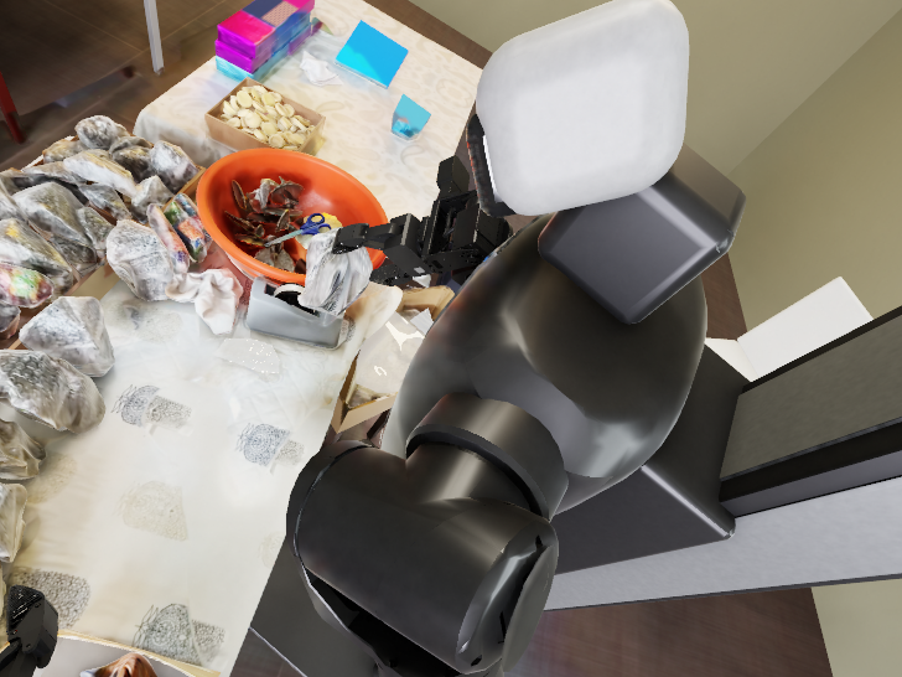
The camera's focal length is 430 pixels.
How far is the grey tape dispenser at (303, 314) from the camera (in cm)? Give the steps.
Actual size: about 18.3 cm
Opposite edges: (249, 301), (341, 324)
Size in the image = sqrt((341 - 249)^2 + (324 - 301)^2) = 95 px
Depth = focal length * actual size / size in the image = 430 * 18.3 / 95 = 82.8 cm
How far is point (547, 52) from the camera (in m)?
0.210
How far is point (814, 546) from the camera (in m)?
0.285
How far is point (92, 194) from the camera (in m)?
0.785
